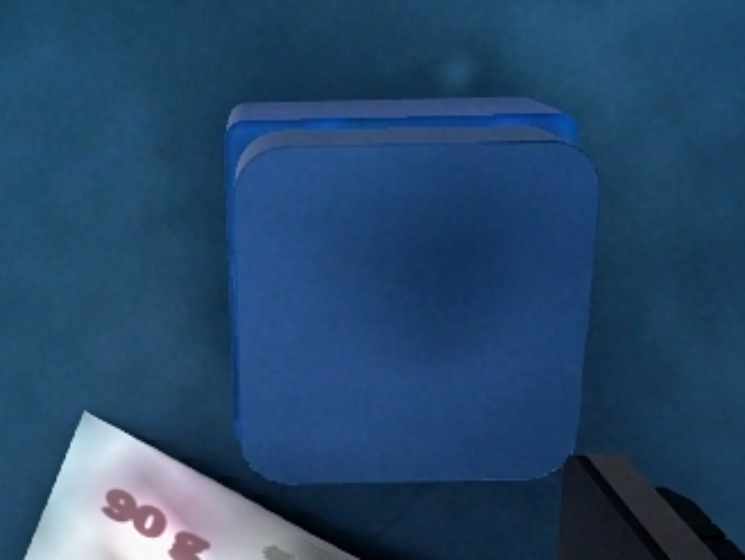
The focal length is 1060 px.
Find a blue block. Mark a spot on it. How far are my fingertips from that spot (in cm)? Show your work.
Where the fingertips would meet: at (257, 509), depth ≈ 15.4 cm
Blue block: at (429, 368), depth ≈ 18.2 cm
Forward = object depth - fingertip depth = 18.2 - 15.4 = 2.8 cm
Right of the fingertips ≈ 3.0 cm
Down from the fingertips ≈ -2.1 cm
Straight-line distance = √(forward² + right² + down²) = √(2.8² + 3.0² + (-2.1)²) = 4.6 cm
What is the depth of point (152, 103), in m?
0.217
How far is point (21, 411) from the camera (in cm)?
24.2
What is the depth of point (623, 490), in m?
0.130
